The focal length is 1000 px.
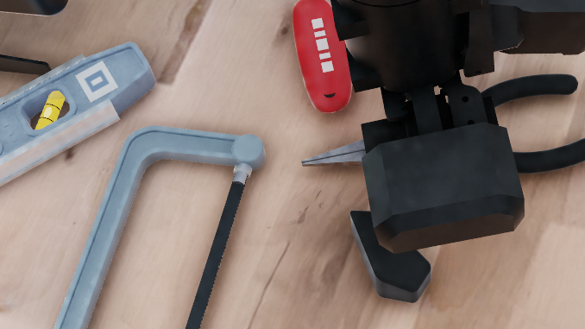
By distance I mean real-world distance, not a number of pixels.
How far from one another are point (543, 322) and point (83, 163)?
26.6 centimetres

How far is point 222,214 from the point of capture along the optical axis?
53.2 centimetres

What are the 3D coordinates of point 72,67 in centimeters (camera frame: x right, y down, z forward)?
(-12.7, -5.6, 57.5)

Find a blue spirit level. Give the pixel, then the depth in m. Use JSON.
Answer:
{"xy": [109, 85], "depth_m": 0.569}

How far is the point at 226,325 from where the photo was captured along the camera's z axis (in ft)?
1.678

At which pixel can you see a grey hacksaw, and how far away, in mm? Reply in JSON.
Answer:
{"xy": [164, 142], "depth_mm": 555}

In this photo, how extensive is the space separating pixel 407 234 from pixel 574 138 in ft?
0.565

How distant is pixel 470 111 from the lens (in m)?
0.431

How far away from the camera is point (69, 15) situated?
0.617 m

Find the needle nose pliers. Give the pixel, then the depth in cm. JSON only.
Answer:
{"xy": [506, 94], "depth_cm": 54.3}

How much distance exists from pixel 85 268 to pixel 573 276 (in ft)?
0.823

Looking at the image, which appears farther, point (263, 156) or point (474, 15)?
point (263, 156)

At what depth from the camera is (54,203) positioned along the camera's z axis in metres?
0.556

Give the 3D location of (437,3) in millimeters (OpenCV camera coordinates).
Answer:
(55, -62, 386)

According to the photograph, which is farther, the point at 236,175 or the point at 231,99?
the point at 231,99

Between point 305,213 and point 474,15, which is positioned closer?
point 474,15

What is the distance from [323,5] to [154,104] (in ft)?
0.373

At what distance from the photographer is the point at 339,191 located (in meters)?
0.540

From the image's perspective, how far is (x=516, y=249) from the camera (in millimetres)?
514

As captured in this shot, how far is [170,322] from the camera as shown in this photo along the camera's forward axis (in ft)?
1.692
